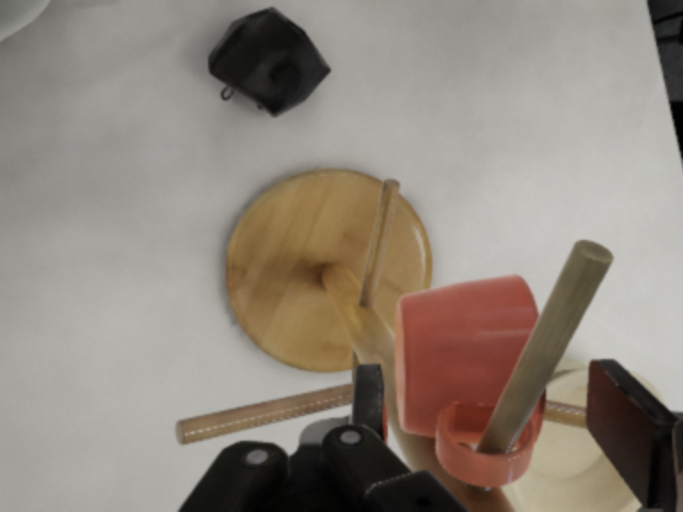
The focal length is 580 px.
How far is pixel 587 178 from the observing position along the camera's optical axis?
48.3 cm

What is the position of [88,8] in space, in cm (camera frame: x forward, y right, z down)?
(40.2, -17.2, -16.8)

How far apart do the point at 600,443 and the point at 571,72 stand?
1.264ft

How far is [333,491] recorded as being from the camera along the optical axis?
11.3 cm

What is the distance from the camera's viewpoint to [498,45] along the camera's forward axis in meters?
0.45

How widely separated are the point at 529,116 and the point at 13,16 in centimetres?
36.5

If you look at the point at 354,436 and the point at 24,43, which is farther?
the point at 24,43

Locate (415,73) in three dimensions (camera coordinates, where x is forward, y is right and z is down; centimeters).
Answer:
(44.3, 5.7, -14.0)

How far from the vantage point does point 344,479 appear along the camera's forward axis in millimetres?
106

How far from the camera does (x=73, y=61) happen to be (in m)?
0.41

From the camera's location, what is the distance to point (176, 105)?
0.42 metres

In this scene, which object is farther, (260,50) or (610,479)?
(610,479)

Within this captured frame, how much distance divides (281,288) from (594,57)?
0.31 metres

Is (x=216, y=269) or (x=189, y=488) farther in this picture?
(x=189, y=488)

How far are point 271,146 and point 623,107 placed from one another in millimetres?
293

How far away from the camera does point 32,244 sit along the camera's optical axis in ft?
1.41

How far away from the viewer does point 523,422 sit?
14.8 cm
